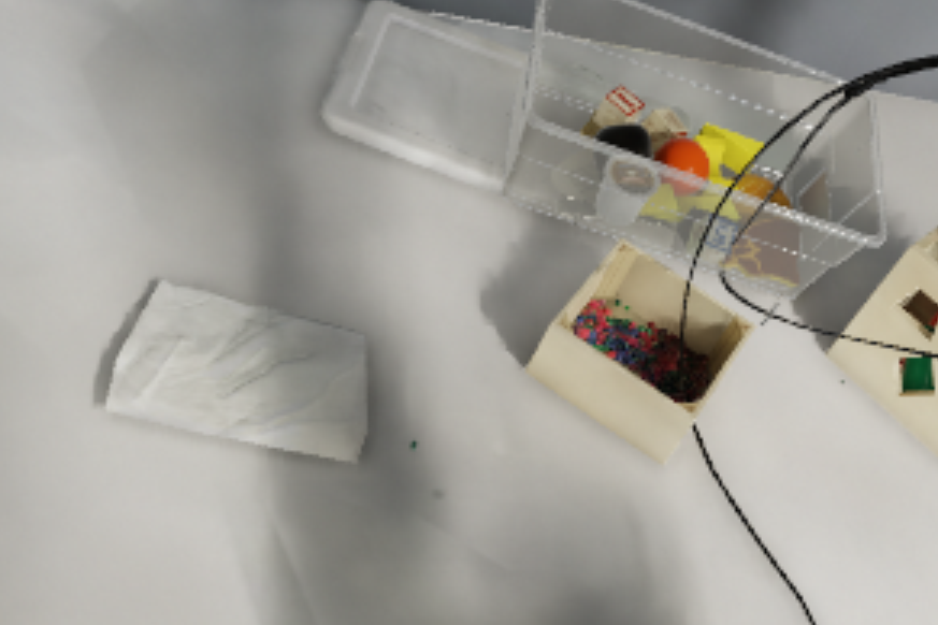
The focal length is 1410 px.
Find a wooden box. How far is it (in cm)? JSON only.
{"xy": [659, 291], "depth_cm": 117.2}
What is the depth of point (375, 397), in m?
1.065
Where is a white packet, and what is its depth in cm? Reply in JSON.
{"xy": [214, 378], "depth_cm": 102.4}
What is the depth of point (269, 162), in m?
1.188
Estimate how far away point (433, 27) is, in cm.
134.3
